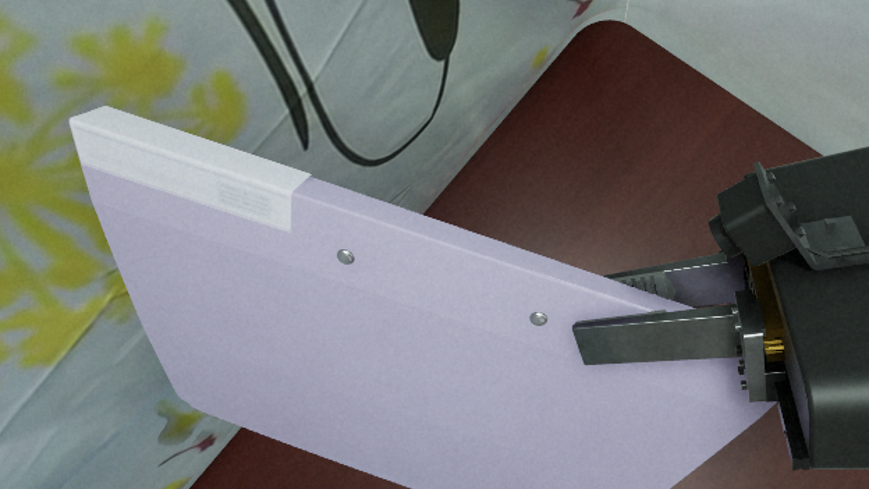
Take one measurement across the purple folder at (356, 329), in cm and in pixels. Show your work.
Actual size ~ 31.9 cm
Edges: (108, 243), (712, 454)
Apparent size = sqrt((712 - 108)**2 + (454 - 243)**2) = 640 px
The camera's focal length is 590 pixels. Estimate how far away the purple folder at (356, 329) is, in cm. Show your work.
Distance from the camera = focal length * actual size / apparent size = 590 * 31.9 / 640 = 29.4 cm
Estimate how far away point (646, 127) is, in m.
0.62
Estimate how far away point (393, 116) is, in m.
0.46
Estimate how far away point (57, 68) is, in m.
0.24
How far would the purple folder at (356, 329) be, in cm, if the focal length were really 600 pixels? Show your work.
Distance from the camera = focal length * actual size / apparent size = 600 * 31.9 / 640 = 29.9 cm
